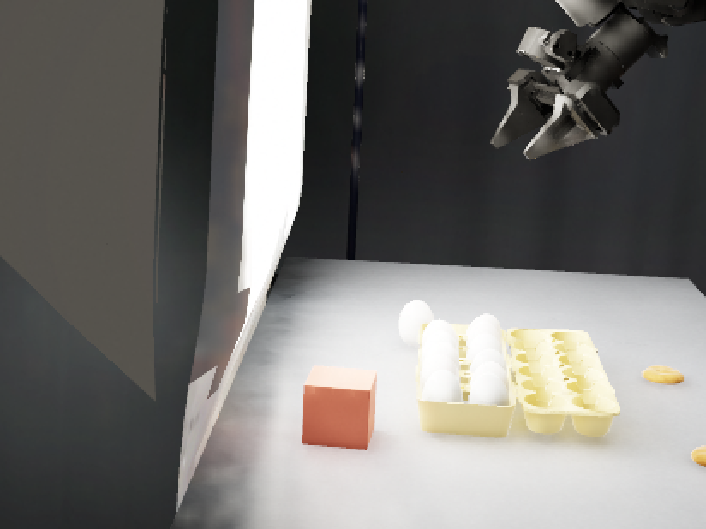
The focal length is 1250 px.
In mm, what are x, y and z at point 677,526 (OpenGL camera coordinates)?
(259, -209, -1014)

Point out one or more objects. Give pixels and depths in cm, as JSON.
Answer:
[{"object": "orange cube", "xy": [352, 425], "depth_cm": 113.6}, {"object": "yellow egg carton", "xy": [557, 363], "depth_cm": 129.3}]

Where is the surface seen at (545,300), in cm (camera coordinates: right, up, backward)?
(26.0, -4.8, -169.7)

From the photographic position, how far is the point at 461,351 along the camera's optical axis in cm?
133.3

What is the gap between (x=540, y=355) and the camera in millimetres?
1377

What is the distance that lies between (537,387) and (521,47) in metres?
0.395

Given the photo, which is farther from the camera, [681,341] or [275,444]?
[681,341]

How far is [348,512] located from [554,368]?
359 millimetres

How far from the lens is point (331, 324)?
1534mm

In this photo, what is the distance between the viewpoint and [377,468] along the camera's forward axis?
1.101m

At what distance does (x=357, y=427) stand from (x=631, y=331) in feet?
1.820

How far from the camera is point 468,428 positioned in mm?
1181

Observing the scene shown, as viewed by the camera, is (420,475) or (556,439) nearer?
(420,475)

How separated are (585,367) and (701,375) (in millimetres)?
159

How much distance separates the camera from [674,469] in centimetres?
113.0

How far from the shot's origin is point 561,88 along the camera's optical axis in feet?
4.731

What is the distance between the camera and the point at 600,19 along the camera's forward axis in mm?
1393

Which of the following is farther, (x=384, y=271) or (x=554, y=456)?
(x=384, y=271)
